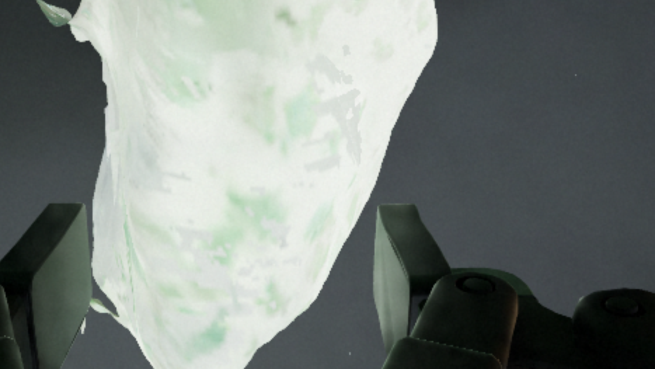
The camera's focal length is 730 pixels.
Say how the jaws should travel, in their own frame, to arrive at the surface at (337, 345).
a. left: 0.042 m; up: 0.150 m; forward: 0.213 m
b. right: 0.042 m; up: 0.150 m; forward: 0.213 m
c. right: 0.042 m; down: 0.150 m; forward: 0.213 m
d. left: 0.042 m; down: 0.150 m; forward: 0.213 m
c
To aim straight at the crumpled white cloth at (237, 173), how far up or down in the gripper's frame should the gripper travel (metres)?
Up: 0.007 m
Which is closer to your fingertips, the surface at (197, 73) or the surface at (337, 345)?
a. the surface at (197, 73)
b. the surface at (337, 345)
a
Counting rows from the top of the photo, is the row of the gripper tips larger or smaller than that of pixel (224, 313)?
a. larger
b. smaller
b
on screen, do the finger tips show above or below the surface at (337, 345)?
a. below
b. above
b
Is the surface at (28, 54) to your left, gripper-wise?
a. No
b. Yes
b
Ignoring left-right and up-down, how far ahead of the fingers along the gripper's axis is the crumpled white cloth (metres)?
0.027 m
